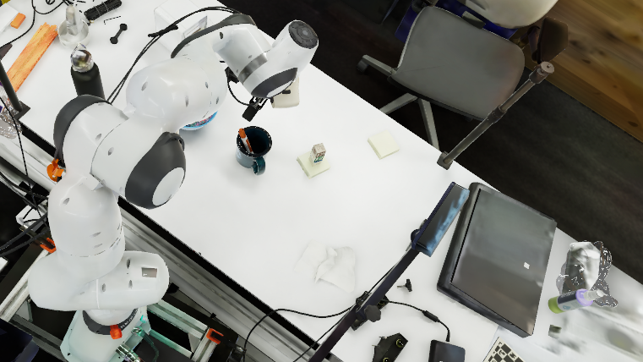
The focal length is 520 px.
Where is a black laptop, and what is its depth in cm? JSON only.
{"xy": [493, 257], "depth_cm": 156.1}
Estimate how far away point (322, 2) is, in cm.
294.4
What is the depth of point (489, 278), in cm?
153.1
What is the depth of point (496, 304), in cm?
150.2
